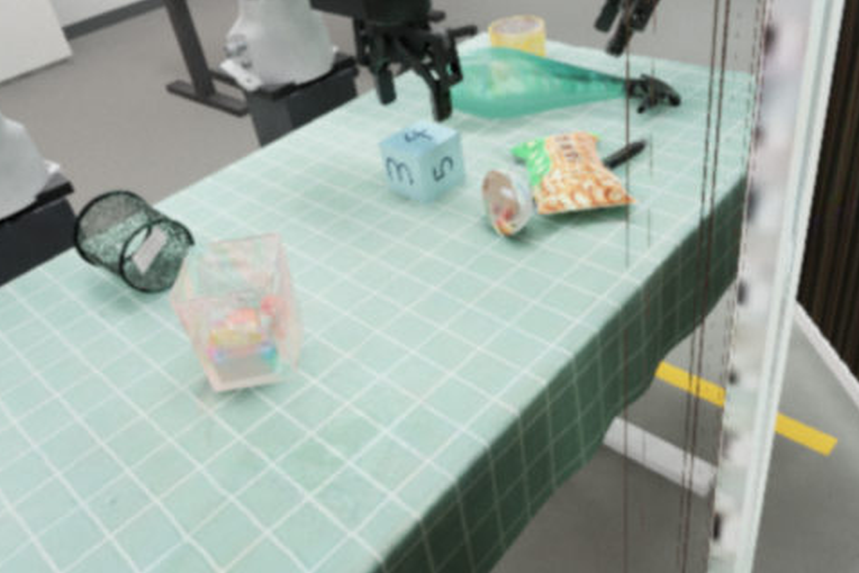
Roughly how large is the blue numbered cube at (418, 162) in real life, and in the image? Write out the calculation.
True size ≈ 9.7 cm
Opposite edges: (383, 170), (462, 153)
Size in the image = sqrt((462 - 383)^2 + (170 - 153)^2) = 81 px
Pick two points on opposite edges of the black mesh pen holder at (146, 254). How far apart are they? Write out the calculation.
True size ≈ 7.9 cm
Opposite edges: (112, 273), (150, 207)
Size in the image = sqrt((150 - 112)^2 + (273 - 207)^2) = 76 px
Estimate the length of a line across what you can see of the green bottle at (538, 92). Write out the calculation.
True size ≈ 7.5 cm
Opposite edges: (538, 55), (538, 113)
Size in the image = 113 - 55 = 58 px
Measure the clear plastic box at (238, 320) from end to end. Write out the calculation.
True size ≈ 13.3 cm
Opposite edges: (217, 241), (257, 385)
Size in the image = sqrt((257 - 217)^2 + (385 - 241)^2) = 149 px
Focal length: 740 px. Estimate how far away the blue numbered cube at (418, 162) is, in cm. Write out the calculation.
Depth = focal length * true size / size in the image = 740 * 9.7 / 81 = 88.6 cm
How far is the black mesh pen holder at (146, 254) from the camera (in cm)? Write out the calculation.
Depth = focal length * true size / size in the image = 740 * 7.9 / 76 = 76.9 cm
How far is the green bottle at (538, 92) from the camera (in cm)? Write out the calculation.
Depth = focal length * true size / size in the image = 740 * 7.5 / 58 = 95.7 cm
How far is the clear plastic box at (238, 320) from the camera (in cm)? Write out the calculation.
Depth = focal length * true size / size in the image = 740 * 13.3 / 149 = 66.1 cm
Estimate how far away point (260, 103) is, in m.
1.279
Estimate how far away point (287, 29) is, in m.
1.188
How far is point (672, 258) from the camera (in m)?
0.752
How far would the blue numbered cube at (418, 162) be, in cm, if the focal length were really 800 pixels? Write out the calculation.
Depth = focal length * true size / size in the image = 800 * 9.7 / 81 = 95.8 cm
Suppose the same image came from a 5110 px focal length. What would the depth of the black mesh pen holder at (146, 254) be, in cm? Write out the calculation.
Depth = focal length * true size / size in the image = 5110 * 7.9 / 76 = 531.2 cm
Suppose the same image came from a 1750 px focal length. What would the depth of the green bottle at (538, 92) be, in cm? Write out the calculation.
Depth = focal length * true size / size in the image = 1750 * 7.5 / 58 = 226.3 cm
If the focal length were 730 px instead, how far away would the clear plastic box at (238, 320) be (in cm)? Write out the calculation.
Depth = focal length * true size / size in the image = 730 * 13.3 / 149 = 65.2 cm
